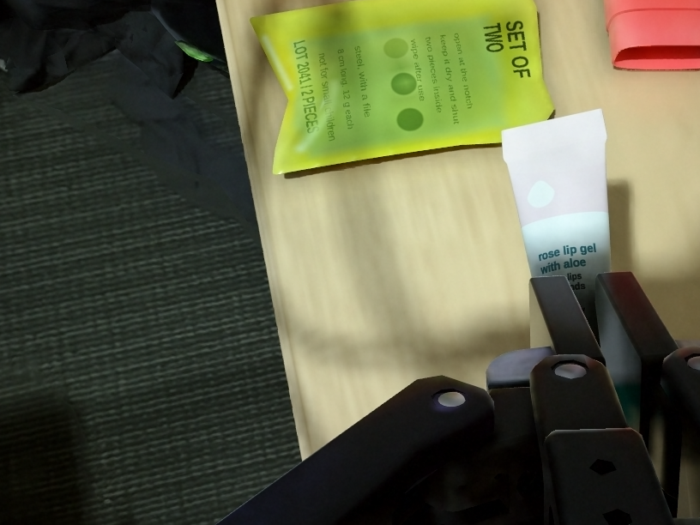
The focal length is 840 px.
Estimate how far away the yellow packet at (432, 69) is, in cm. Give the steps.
Actual size ≈ 9.1 cm
Edges: (284, 92), (540, 54)
Size in pixels = √((540 - 284)² + (92 - 54)²) = 259 px
Distance = focal length · actual size / size in pixels = 840 · 9.1 / 259 = 29.5 cm
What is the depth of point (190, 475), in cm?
98.9
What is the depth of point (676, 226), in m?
0.292
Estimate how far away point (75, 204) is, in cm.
107.5
